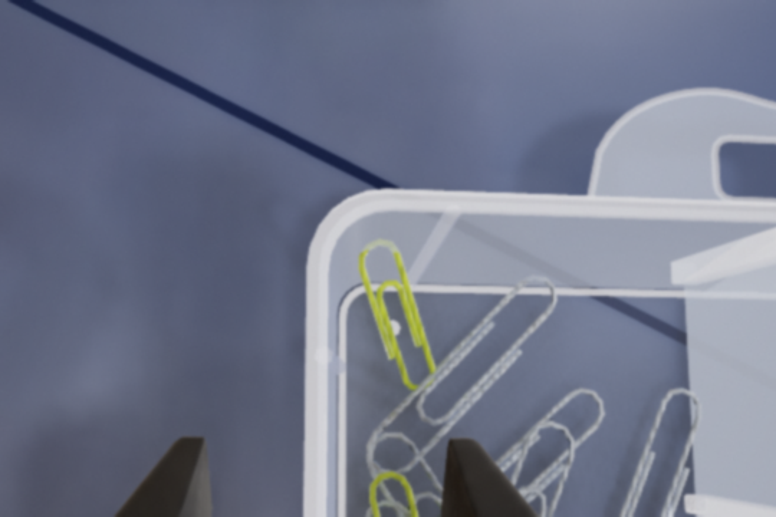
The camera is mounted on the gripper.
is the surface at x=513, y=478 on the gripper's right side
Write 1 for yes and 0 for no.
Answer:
1
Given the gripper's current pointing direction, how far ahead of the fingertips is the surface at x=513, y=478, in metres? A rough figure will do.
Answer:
0.04 m
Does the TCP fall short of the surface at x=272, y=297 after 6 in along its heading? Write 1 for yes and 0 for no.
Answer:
0
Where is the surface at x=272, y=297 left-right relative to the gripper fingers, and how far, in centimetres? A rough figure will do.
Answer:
Left 1 cm
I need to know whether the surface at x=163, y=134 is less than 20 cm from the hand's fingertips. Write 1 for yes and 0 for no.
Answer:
1
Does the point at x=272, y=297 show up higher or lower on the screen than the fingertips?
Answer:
Higher
